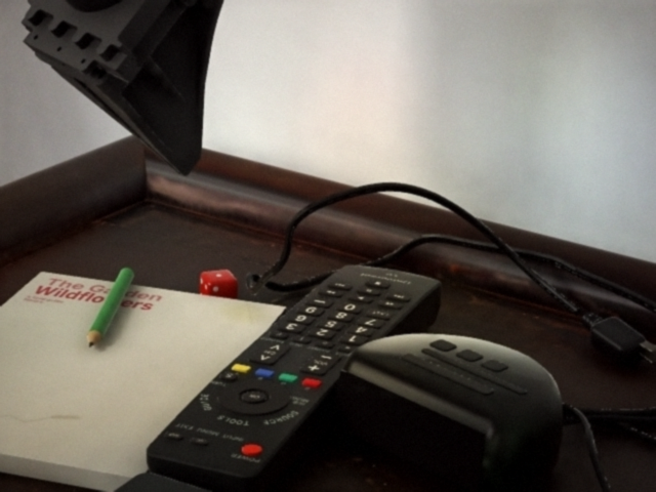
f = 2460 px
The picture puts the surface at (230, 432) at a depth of 0.982 meters.
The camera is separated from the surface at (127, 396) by 1.038 meters.
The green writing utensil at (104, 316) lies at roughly 1.102 meters from the camera.
